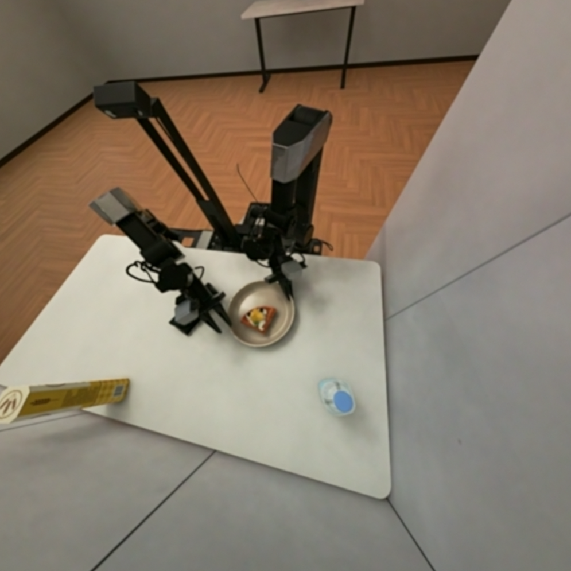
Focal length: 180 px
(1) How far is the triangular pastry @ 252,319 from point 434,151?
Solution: Close to 0.622 m.
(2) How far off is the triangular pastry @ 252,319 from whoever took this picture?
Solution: 0.501 m.
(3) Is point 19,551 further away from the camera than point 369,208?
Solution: Nope.
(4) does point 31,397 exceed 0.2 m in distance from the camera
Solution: Yep.
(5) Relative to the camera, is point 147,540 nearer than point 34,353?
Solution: Yep.
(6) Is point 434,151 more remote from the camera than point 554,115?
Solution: Yep.
